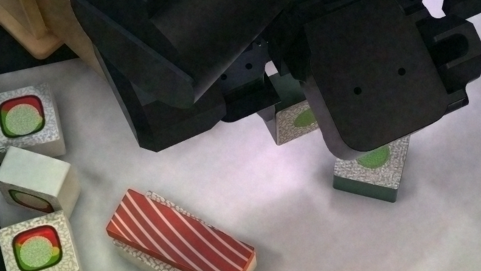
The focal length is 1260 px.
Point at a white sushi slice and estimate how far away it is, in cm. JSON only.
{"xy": [33, 172], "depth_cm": 67.1}
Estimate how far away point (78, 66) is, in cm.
74.0
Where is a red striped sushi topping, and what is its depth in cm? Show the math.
Pixel: (153, 234)
Edges: (169, 264), (191, 218)
Apparent size = sqrt((191 - 169)**2 + (264 - 218)**2) = 51 px
Actual size ~ 2.7 cm
Distance = focal length * actual size / apparent size = 1260 * 2.7 / 51 = 66.7 cm
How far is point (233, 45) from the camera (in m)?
0.429
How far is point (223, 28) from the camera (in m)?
0.421
